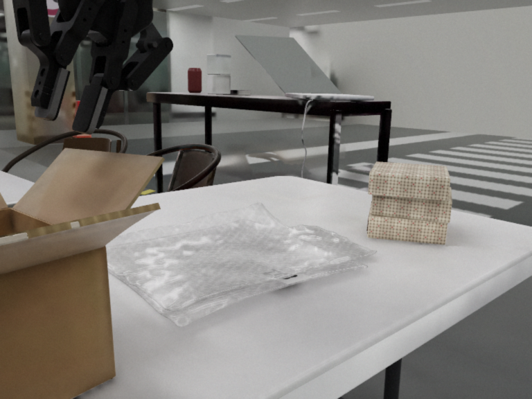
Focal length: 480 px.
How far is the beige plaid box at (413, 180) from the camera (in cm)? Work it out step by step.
Real size ≈ 10.3 cm
Endpoints: (369, 177), (450, 183)
Size in the image = sqrt((450 - 369)^2 + (183 - 177)^2) = 81 px
Depth = focal length * real size / size in the image = 480 * 10.3 / 81 = 61.0 cm
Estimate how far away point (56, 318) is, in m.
0.300
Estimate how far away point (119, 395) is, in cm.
32.5
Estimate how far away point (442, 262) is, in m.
0.588
